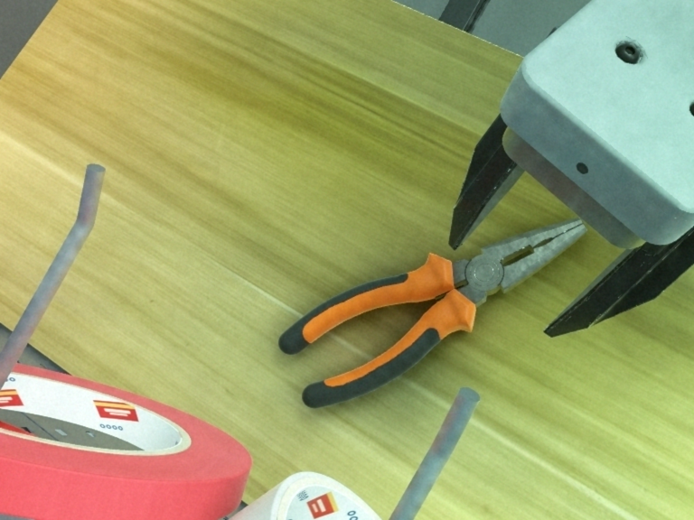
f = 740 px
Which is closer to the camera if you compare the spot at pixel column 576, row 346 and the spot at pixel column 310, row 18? spot at pixel column 576, row 346
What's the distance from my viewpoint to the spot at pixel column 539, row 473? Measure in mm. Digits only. 358
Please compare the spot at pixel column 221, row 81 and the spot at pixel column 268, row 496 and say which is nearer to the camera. spot at pixel column 268, row 496
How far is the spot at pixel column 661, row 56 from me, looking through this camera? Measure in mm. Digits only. 160
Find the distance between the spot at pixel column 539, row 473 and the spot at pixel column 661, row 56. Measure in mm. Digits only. 248
